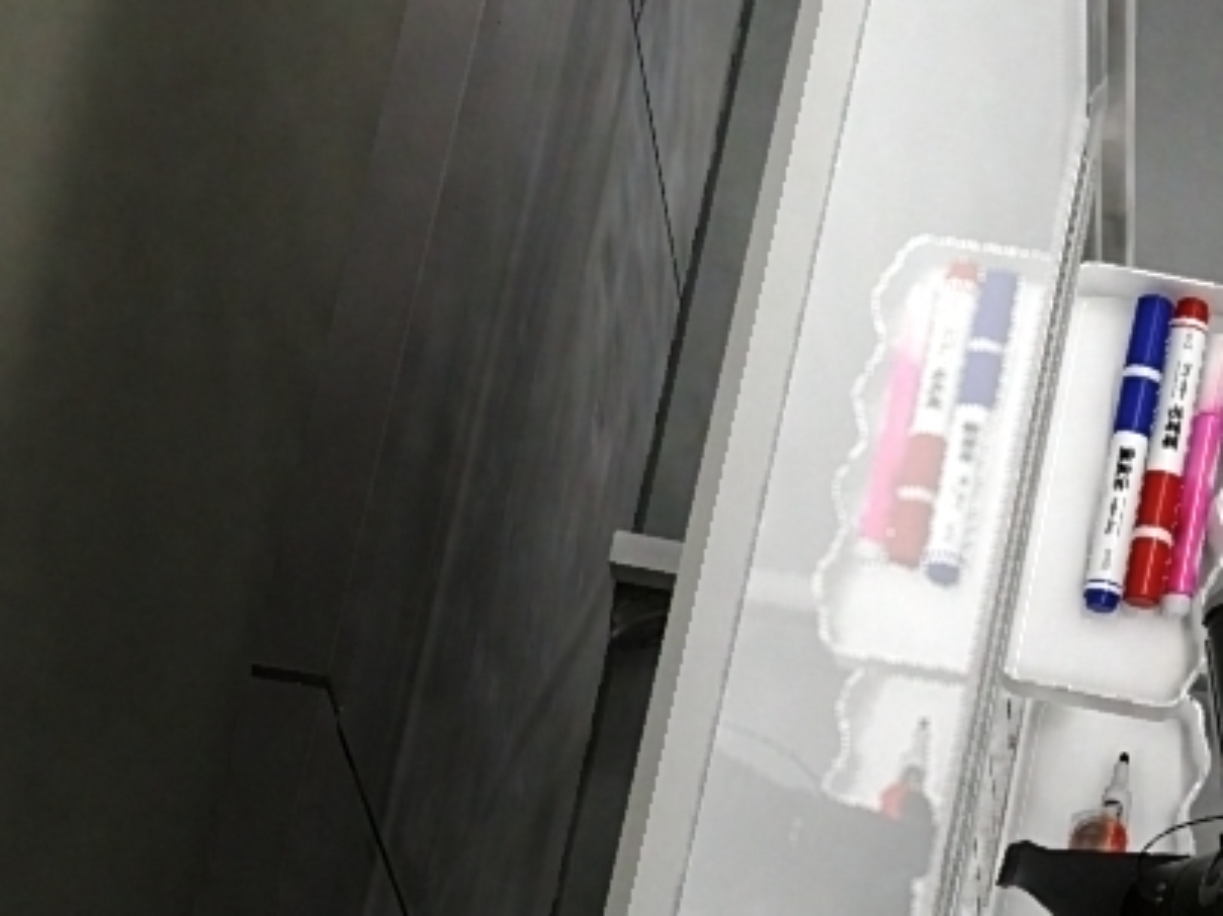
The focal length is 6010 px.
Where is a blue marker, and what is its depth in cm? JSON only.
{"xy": [1115, 547], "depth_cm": 260.0}
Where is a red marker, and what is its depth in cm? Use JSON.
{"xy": [1148, 559], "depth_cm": 259.7}
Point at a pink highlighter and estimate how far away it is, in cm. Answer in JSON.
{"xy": [1197, 450], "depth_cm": 262.2}
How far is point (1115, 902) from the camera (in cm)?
263.9
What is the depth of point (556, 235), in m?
2.864
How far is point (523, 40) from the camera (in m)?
2.685
